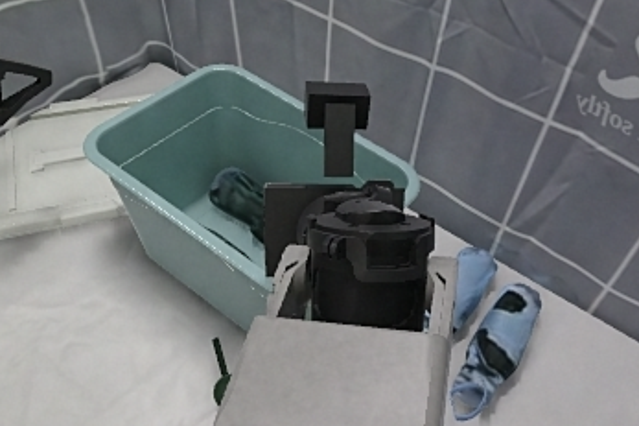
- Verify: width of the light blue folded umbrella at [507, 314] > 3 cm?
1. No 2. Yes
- 2
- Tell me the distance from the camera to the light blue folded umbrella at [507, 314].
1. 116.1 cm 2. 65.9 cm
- 2
